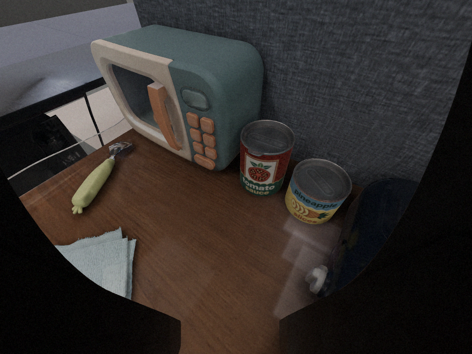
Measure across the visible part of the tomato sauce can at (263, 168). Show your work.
True span: about 6.0 cm
Endpoints: (240, 166), (285, 171)
Apparent span = sqrt((285 - 240)^2 + (171 - 166)^2) = 45 px
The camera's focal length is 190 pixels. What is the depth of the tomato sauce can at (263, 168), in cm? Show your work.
Depth = focal length * true span / apparent span = 190 * 6.0 / 45 = 25.3 cm
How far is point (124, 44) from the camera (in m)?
0.240
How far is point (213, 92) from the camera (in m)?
0.194
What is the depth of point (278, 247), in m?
0.228
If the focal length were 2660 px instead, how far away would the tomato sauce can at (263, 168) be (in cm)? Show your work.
Depth = focal length * true span / apparent span = 2660 * 6.0 / 45 = 354.7 cm
